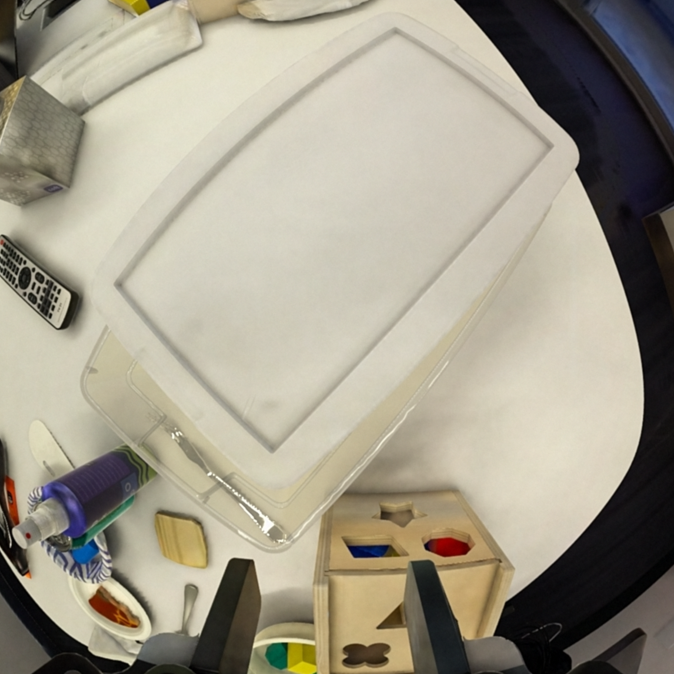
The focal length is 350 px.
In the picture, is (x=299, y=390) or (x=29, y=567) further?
(x=29, y=567)

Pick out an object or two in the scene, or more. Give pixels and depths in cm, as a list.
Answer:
- tissue box (16, 163): 22.7 cm
- purple spray bottle (99, 481): 22.9 cm
- white bin lid (237, 277): 20.0 cm
- light tan slab (176, 543): 32.2 cm

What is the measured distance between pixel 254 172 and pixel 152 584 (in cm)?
49.3

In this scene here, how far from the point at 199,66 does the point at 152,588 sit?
26.72 inches

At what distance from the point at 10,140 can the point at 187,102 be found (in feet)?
0.70

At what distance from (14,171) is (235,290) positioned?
34.9 centimetres

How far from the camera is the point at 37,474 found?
0.33 m

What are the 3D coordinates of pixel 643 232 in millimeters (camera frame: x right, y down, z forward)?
(1315, -455, 1034)

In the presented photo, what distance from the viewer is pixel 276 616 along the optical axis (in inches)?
12.95

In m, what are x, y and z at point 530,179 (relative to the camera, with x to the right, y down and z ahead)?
(0.128, -0.105, 0.190)

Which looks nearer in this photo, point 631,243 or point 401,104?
point 401,104

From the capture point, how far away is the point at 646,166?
3.364ft

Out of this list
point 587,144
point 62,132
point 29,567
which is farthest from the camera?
point 587,144

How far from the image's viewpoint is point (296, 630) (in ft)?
0.96

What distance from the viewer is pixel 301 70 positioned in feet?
0.64

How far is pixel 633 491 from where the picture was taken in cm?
105.4

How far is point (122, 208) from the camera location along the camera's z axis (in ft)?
1.06

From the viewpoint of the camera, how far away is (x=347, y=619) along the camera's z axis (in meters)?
0.19
